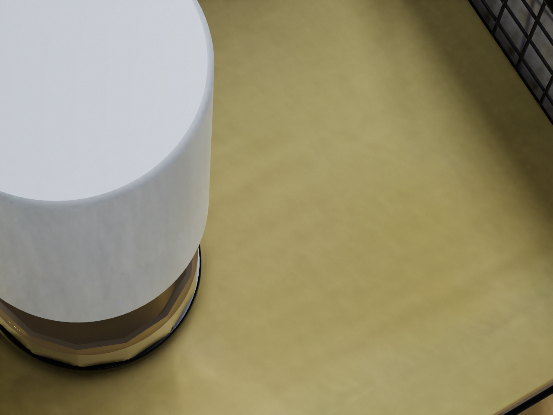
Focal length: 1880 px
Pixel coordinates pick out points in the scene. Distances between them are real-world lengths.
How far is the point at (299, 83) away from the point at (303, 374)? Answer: 9.0 cm
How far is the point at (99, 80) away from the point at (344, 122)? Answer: 17.3 cm
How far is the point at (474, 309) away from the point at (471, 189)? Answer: 3.7 cm
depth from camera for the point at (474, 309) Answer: 55.0 cm
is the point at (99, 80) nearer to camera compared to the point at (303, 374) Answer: yes
